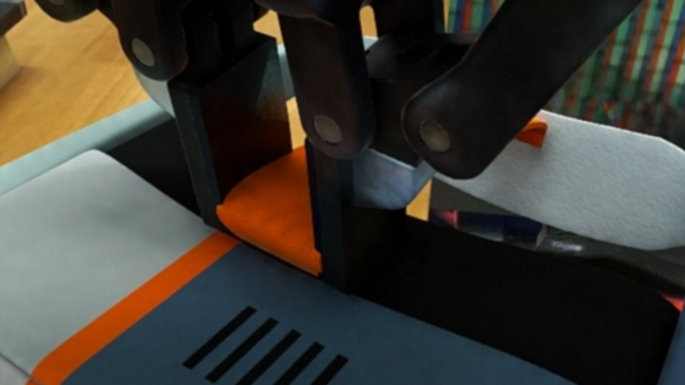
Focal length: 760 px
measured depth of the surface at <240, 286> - 149 millimeters
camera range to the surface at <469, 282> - 154 millimeters
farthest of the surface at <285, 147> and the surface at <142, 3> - the surface at <285, 147>
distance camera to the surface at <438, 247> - 161 millimeters
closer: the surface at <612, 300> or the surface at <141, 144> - the surface at <612, 300>
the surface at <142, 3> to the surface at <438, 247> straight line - 75 millimeters
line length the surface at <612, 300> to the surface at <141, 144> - 119 millimeters
